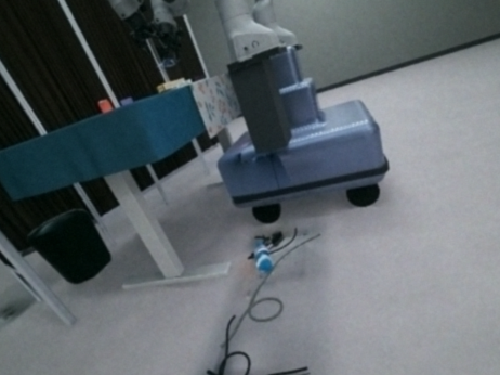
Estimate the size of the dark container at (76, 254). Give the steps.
Physical size ≈ 36.8 cm
Edges: (53, 218), (87, 279)
Apparent size = √((87 - 53)² + (279 - 218)²) = 70 px
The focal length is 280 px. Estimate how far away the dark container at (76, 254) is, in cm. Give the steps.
Depth = focal length × physical size / apparent size = 280 × 36.8 / 70 = 147.2 cm
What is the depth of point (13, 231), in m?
1.431
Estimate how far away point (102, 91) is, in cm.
184.5
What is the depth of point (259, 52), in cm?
99.5
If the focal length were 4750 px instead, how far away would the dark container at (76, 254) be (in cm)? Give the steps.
Depth = focal length × physical size / apparent size = 4750 × 36.8 / 70 = 2497.1 cm
